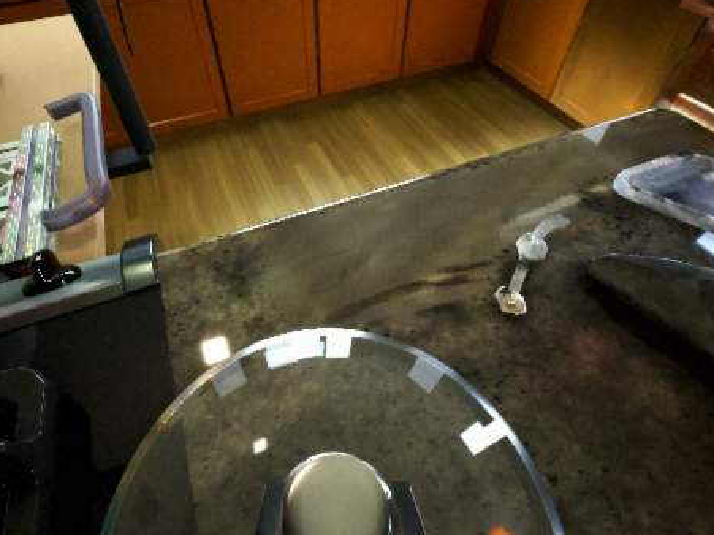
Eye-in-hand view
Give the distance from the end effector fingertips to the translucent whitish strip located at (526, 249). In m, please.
Something like 0.232 meters.
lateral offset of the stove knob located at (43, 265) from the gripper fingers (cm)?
Best guess: 23.2 centimeters to the left.
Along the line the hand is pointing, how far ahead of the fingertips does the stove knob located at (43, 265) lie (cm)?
Still 18.7 centimeters.
